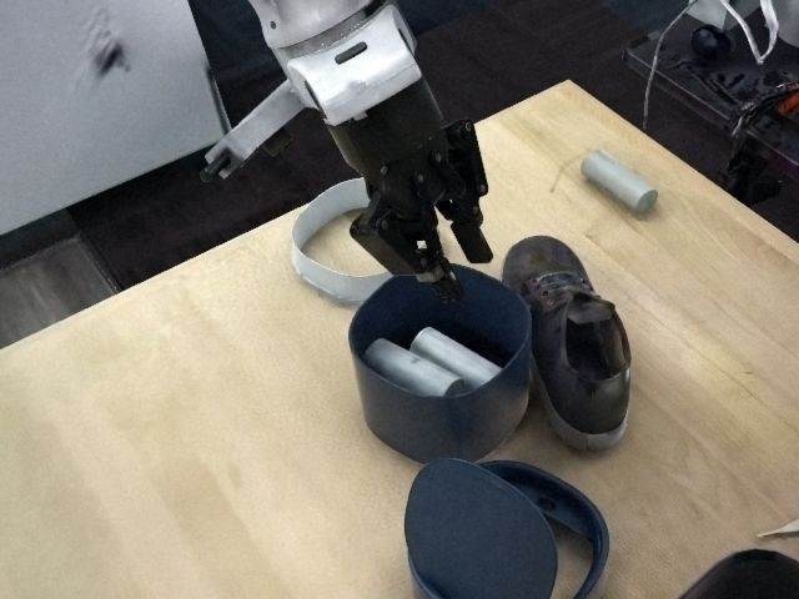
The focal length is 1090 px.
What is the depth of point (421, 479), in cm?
73.3
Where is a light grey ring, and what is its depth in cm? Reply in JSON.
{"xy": [332, 286], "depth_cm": 100.0}
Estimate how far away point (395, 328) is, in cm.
93.3
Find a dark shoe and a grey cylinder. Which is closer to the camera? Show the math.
Dark shoe: at (581, 355), depth ~ 92.1 cm
Grey cylinder: at (593, 170), depth ~ 108.2 cm
Depths: 92.1 < 108.2
Closer: dark shoe
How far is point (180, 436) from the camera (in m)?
0.92
